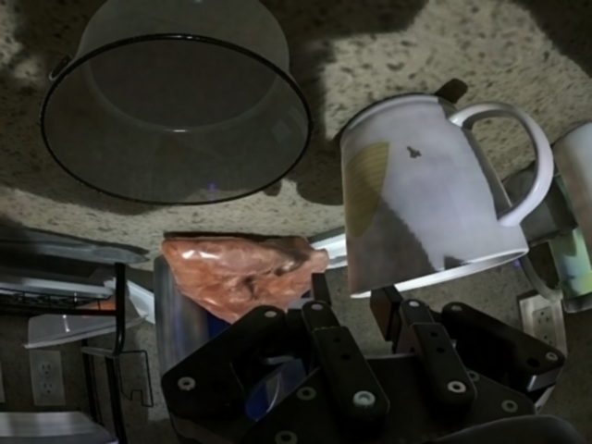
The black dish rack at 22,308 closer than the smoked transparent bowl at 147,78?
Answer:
No
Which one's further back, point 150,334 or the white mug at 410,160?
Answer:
point 150,334
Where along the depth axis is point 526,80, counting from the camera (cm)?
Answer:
13.9
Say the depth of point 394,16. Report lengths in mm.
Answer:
105
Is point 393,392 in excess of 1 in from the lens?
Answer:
Yes
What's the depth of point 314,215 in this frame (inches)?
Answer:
12.9
